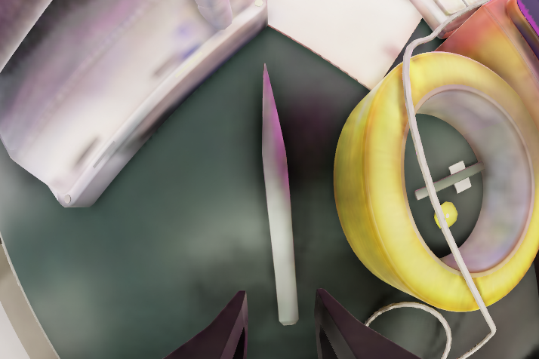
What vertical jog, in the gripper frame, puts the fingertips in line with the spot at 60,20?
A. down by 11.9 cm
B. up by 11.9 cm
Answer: B.
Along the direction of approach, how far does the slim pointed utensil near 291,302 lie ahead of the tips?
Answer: 1.6 cm
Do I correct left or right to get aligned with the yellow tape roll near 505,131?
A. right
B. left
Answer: A.
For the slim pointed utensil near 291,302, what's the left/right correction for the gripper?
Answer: right by 0.6 cm
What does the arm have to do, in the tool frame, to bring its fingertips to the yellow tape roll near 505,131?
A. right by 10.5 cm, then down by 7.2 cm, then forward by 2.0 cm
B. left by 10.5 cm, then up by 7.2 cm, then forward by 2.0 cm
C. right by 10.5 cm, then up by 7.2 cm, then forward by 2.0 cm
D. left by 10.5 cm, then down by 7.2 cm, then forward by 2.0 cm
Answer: C.
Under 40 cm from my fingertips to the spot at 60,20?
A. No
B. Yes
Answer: B.
